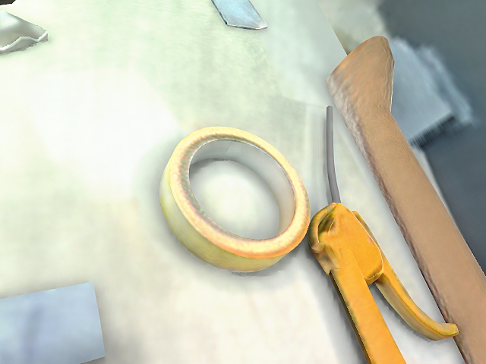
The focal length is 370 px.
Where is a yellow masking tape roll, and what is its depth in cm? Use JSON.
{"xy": [205, 245], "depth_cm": 20.2}
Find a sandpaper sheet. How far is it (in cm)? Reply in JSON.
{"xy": [251, 19], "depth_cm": 40.1}
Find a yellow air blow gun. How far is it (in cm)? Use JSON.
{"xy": [328, 228], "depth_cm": 24.7}
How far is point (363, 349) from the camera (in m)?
0.22
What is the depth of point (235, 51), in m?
0.35
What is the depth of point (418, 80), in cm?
39.1
